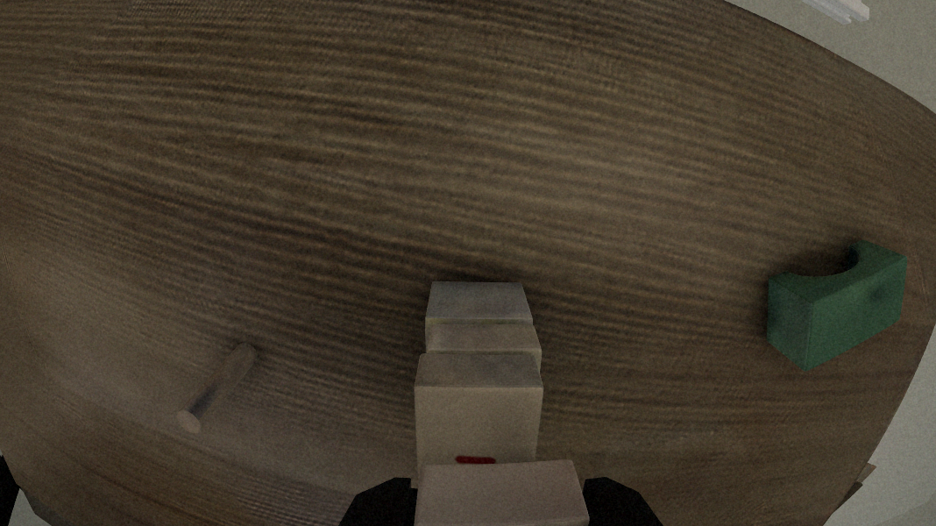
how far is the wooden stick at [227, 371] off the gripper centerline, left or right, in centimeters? Left by 9.0 cm
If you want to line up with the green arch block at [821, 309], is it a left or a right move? Right
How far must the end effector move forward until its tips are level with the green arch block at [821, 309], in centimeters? 4.9 cm
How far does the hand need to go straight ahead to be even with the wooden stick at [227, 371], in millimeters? 59 mm
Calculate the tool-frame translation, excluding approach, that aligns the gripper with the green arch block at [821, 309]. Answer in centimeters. Right by 12.0 cm and up by 1.7 cm
